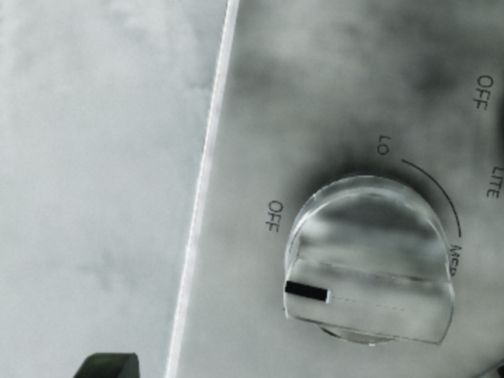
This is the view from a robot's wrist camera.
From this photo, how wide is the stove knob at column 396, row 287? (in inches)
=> 1.6 inches.
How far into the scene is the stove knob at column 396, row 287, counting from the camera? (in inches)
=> 4.9 inches.
